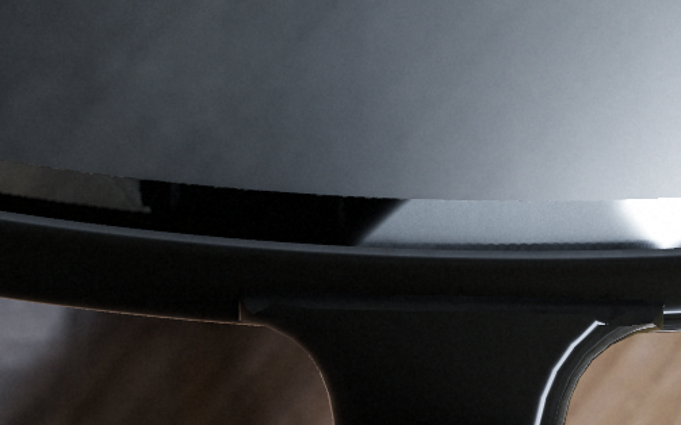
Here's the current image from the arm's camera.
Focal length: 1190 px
How much distance separates the camera from the spot at pixel 272,87, in inches? A rough figure will do. Answer: 4 inches
For this image, determine the depth of the spot at pixel 77,263. (Unit: inches) A rough figure will do. Answer: 4 inches
How far off is the spot at pixel 339,142 from whoever took this picture, in inches? A rough figure will do. Answer: 4 inches
What's the depth of the spot at pixel 137,149 in this frame, in inches? A rough figure will do. Answer: 4 inches
